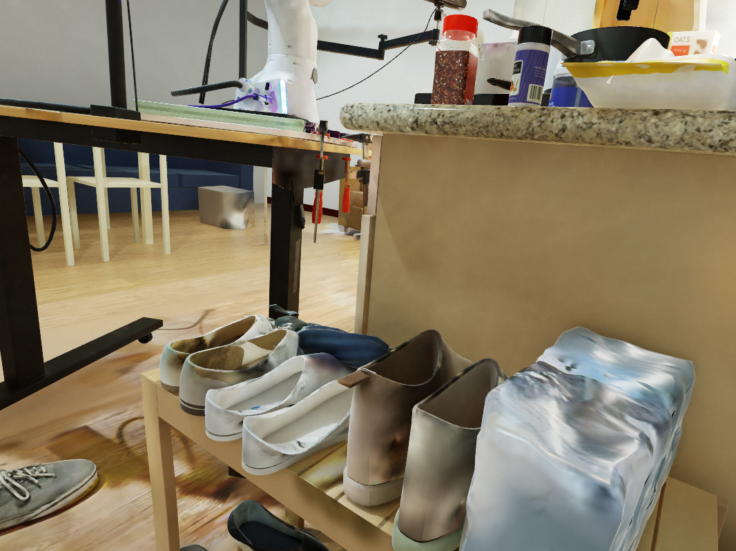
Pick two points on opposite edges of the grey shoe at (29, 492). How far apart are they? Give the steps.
Real size: about 10.8 cm
Edges: (20, 467), (38, 517)
Apparent size = sqrt((38 - 20)^2 + (517 - 467)^2) = 53 px
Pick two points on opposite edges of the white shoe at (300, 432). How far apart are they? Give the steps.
Real size: about 5.9 cm
Edges: (289, 405), (309, 455)
Apparent size = sqrt((309 - 289)^2 + (455 - 405)^2) = 54 px
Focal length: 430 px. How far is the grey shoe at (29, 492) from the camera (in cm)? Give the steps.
Depth = focal length * real size / apparent size = 430 * 10.8 / 53 = 87.6 cm
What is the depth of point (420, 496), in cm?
34.6
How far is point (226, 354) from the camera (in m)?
0.598
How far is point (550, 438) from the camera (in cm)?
29.2
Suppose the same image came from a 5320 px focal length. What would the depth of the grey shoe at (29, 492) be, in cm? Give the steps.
Depth = focal length * real size / apparent size = 5320 * 10.8 / 53 = 1084.1 cm
